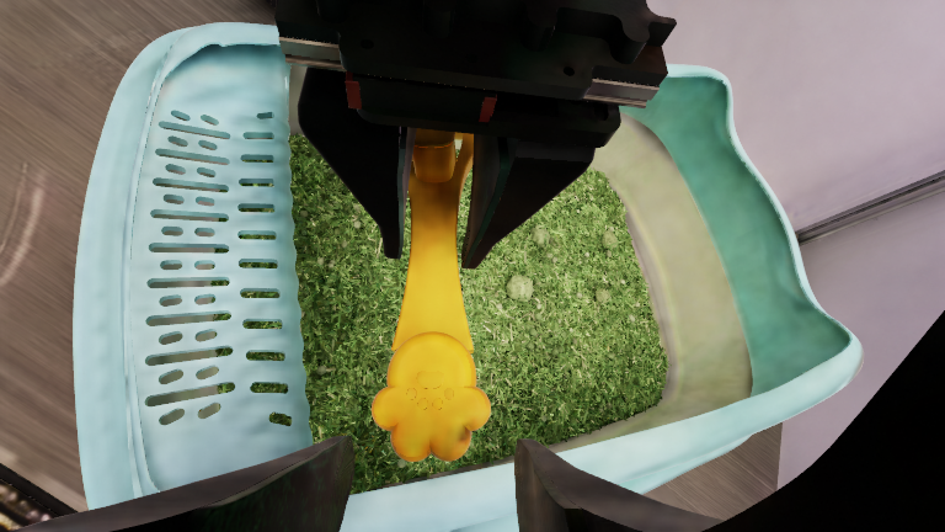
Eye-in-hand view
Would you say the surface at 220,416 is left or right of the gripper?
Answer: left
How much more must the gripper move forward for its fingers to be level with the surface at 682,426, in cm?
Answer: 7.1
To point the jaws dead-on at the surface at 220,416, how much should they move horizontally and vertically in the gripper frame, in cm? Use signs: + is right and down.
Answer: [-10.1, 5.4]
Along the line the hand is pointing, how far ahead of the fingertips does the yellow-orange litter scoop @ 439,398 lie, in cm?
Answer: 2.3
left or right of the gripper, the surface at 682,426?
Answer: right
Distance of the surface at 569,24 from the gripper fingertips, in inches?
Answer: 4.1
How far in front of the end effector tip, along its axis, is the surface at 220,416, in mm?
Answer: 53
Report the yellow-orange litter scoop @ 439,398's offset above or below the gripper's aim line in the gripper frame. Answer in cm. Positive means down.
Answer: 1.2
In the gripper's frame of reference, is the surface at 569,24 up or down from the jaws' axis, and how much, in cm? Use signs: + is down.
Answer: -9.6
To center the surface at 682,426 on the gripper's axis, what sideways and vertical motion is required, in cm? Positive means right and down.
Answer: [11.8, 8.1]
